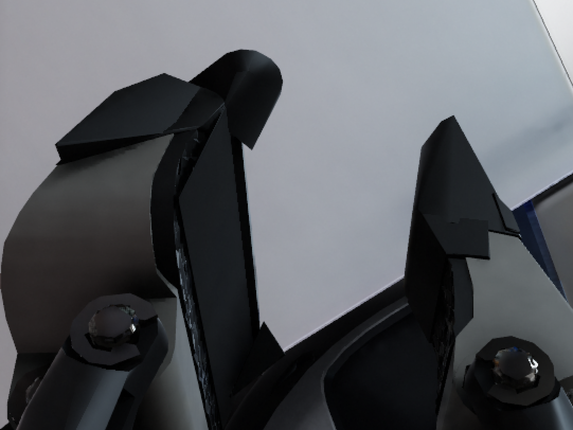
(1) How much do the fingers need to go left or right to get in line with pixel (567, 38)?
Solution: Right: 83 mm
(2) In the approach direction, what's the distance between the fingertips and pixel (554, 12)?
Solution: 153 mm
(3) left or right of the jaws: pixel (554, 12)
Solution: Right
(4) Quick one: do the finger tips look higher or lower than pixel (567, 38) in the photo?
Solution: Lower
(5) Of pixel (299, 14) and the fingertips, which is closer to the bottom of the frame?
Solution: The fingertips
